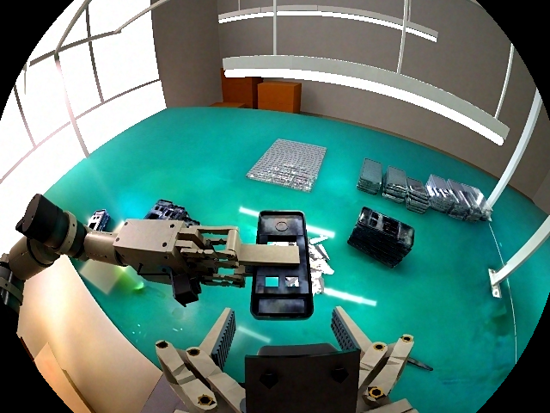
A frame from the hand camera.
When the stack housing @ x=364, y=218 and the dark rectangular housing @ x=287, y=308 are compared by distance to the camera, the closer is the dark rectangular housing.
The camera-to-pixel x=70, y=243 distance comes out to 16cm.
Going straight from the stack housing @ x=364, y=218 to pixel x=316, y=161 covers 36cm.
